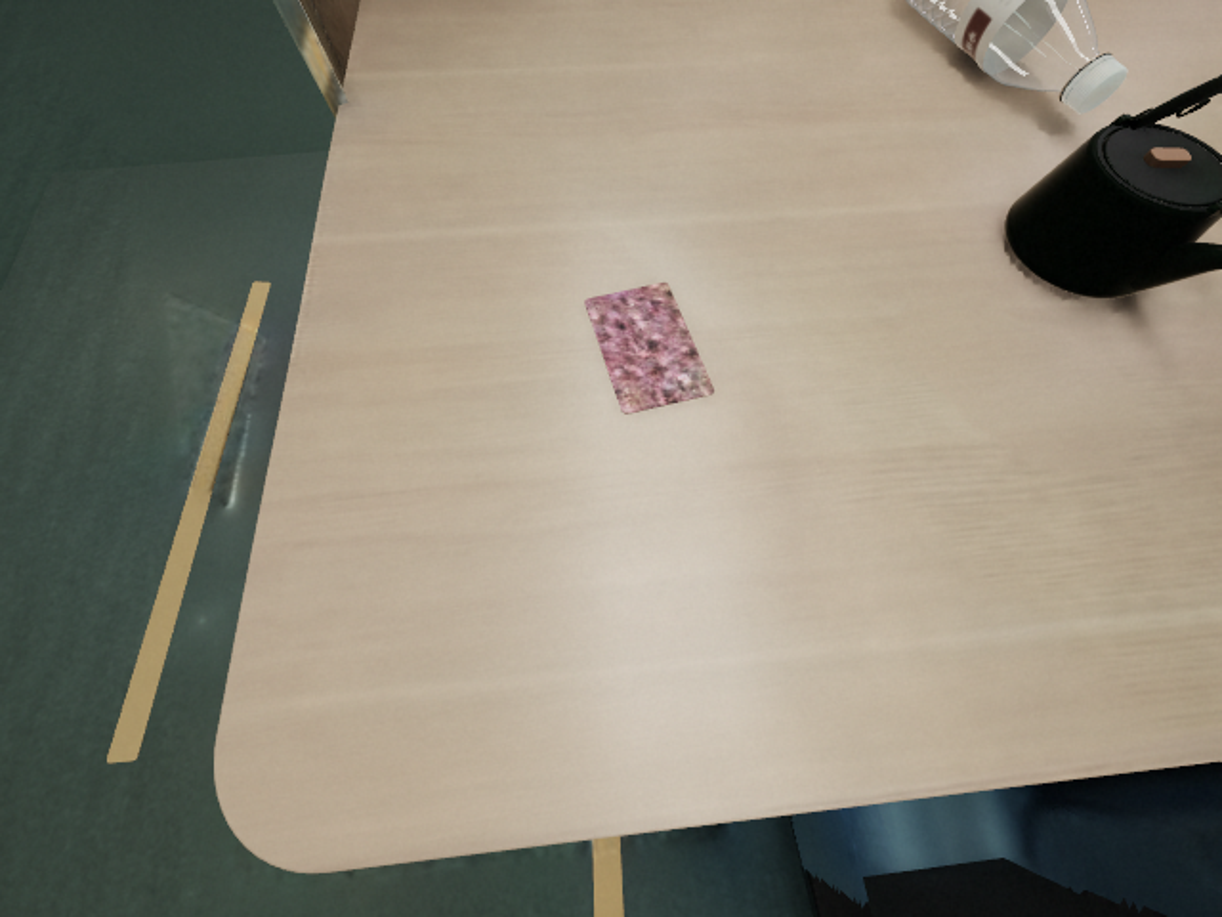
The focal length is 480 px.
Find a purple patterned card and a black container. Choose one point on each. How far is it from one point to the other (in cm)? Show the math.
Purple patterned card: at (669, 373), depth ≈ 28.1 cm
Black container: at (1095, 234), depth ≈ 28.2 cm
Offset across the image ≈ 26.1 cm
Depth offset = 28.2 - 28.1 = 0.1 cm
Straight-line distance = sqrt(offset across the image^2 + depth offset^2) = sqrt(26.1^2 + 0.1^2) = 26.1 cm
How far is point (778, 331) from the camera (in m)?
0.30
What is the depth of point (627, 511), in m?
0.25
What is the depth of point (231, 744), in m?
0.21
